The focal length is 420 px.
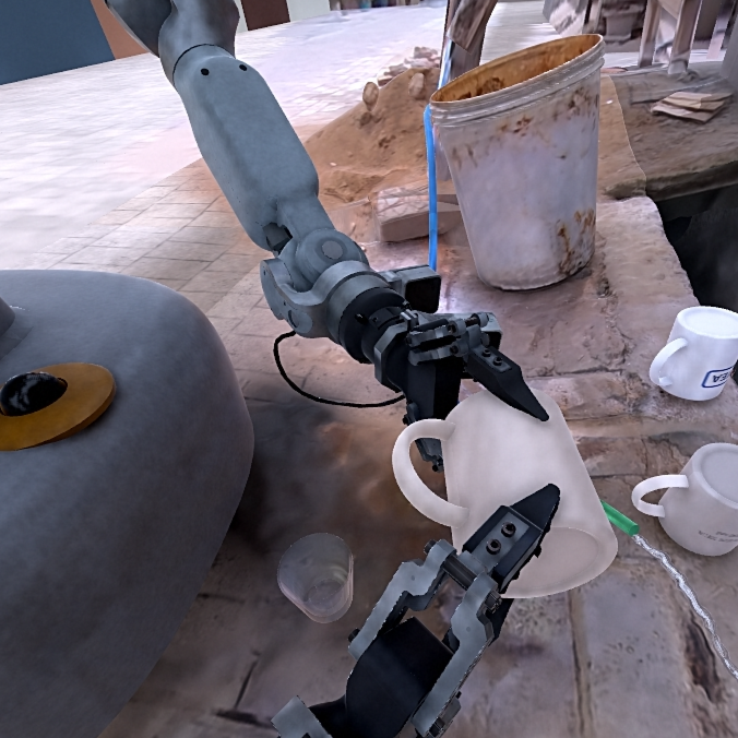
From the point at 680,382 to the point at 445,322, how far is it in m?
0.434

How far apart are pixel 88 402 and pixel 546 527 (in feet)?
1.071

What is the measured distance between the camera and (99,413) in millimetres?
337

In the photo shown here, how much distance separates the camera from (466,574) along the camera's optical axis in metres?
0.127

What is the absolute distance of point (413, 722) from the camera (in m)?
0.122

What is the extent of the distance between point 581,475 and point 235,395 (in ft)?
1.309

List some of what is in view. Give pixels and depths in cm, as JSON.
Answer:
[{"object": "block", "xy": [409, 224], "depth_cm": 118.2}, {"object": "white stained bucket", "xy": [523, 225], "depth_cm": 82.2}, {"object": "clear drinking glass", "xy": [329, 558], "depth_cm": 46.4}, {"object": "white mug", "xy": [690, 511], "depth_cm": 37.9}]

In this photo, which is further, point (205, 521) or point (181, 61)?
point (181, 61)

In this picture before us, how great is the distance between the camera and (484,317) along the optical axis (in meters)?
0.258

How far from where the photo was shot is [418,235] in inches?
47.69

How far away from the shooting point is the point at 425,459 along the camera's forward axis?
331 millimetres

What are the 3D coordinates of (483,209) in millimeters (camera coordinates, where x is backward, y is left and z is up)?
(-847, -234, 305)

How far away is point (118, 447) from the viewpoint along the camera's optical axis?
33.5cm

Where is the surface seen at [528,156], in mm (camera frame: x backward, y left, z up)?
(-741, -283, 356)

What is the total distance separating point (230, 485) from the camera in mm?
467

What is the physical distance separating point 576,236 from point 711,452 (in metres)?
0.577

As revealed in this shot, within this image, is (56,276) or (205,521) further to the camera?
(56,276)

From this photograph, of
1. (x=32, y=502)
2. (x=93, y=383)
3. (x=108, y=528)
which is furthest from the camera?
(x=93, y=383)
